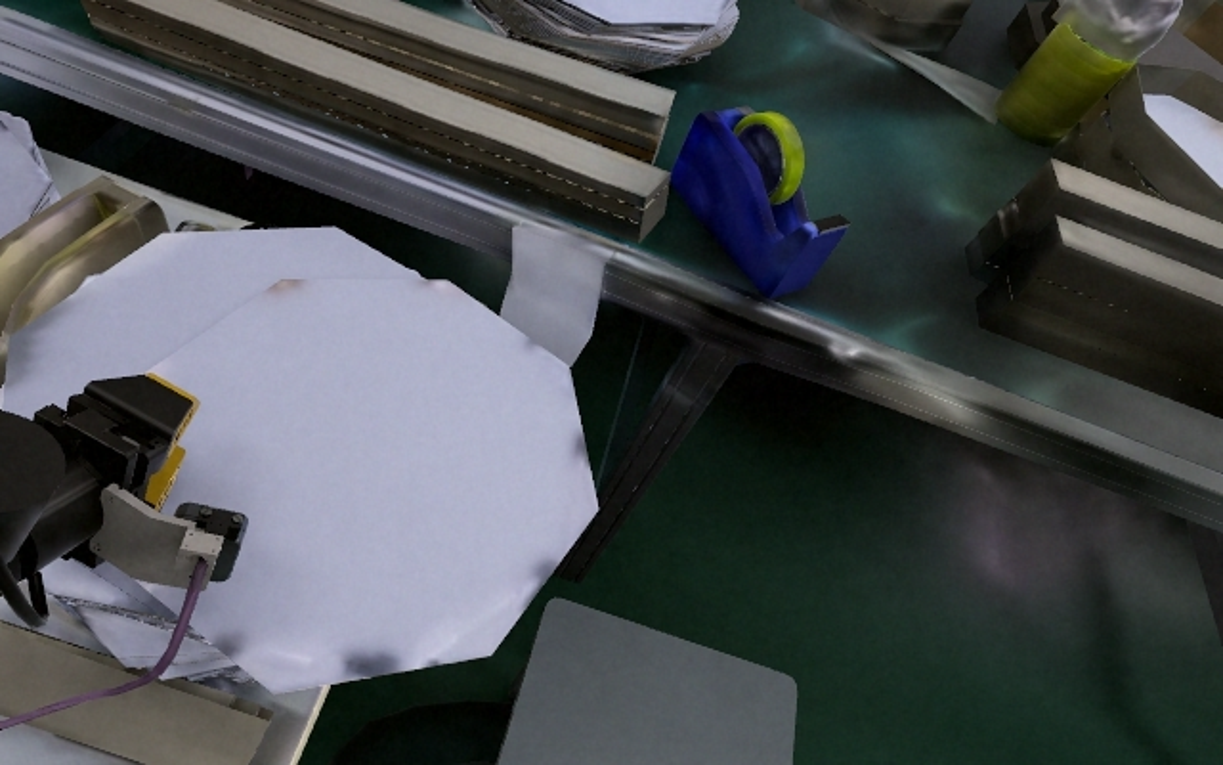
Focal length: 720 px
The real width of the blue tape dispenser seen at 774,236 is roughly 12.9 centimetres.
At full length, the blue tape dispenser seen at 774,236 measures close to 21.0 centimetres.
